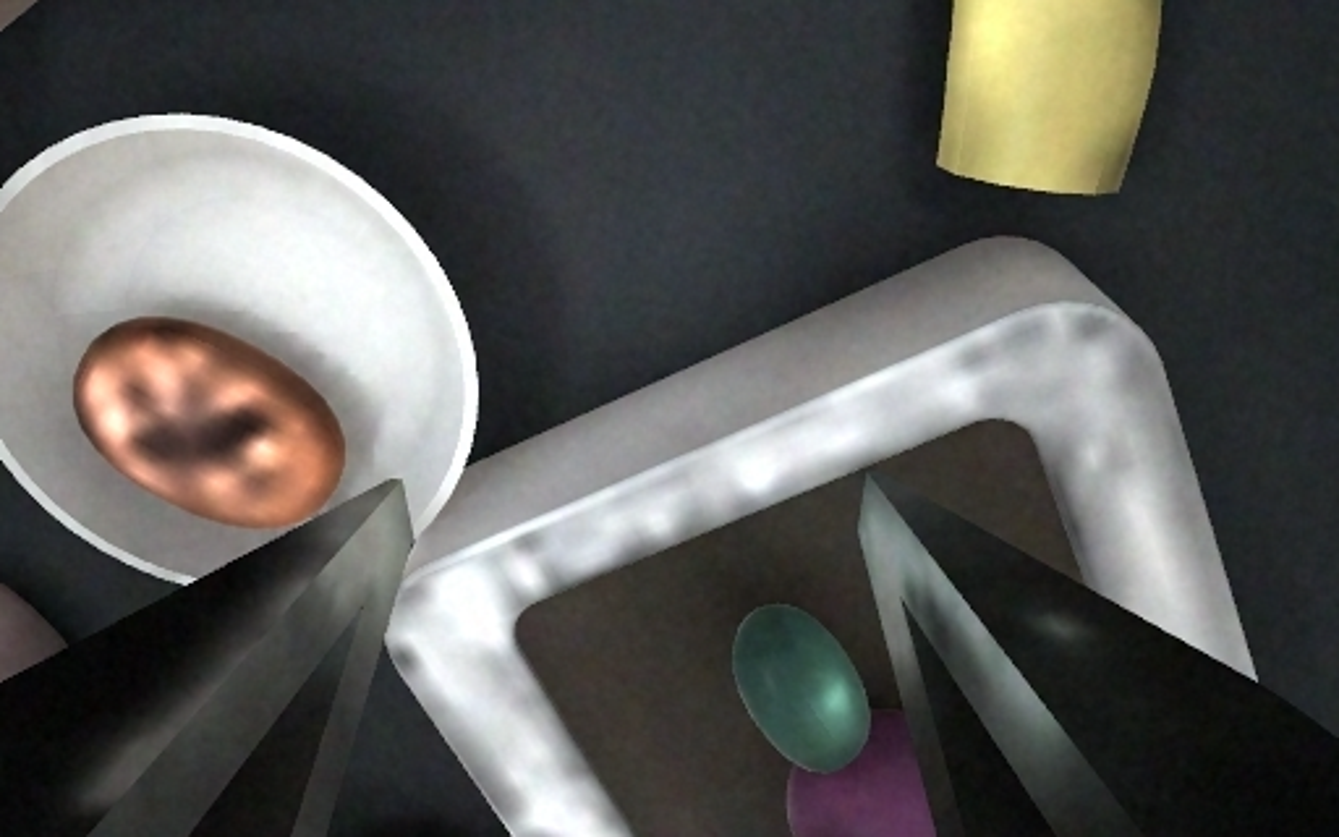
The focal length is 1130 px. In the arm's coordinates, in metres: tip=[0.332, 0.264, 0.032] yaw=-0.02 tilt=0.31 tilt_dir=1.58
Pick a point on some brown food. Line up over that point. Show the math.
Brown food: pixel (210, 406)
Spot straight below the gripper: (655, 243)
Offset right in the image: about -0.088 m
Offset up in the image: about -0.028 m
Image right, in the arm's axes = (cos(yaw), sin(yaw)) = (cos(-0.02), sin(-0.02)) = (1.000, -0.020)
Image up, in the arm's axes = (-sin(yaw), cos(yaw)) = (0.020, 1.000)
Move = offset right * image right + offset up * image up = -0.088 * (1.000, -0.020) + (-0.028) * (0.020, 1.000) = (-0.089, -0.026) m
Goal = tip + move = (0.332, 0.264) + (-0.089, -0.026) = (0.243, 0.238) m
Length of the move = sqrt((-0.089)^2 + (-0.026)^2) = 0.093 m
Lined up before the move (within 0.02 m)? 0.093 >= 0.02, so no
